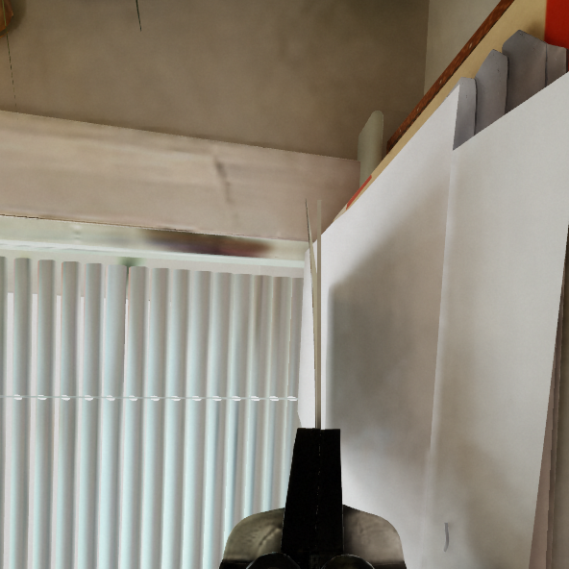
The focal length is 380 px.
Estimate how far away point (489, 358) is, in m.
0.079
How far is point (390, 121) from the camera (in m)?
0.398
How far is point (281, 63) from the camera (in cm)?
37.2
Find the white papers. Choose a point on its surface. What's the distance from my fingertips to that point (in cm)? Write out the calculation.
Where the fingertips would meet: pixel (320, 455), depth ≈ 11.3 cm
White papers: pixel (511, 89), depth ≈ 10.0 cm
Ahead = object depth - fingertip depth = 10.0 - 11.3 = -1.3 cm
Right of the fingertips ≈ 5.1 cm
Down from the fingertips ≈ -10.1 cm
Distance = sqrt(ahead^2 + right^2 + down^2) = sqrt((-1.3)^2 + 5.1^2 + (-10.1)^2) = 11.4 cm
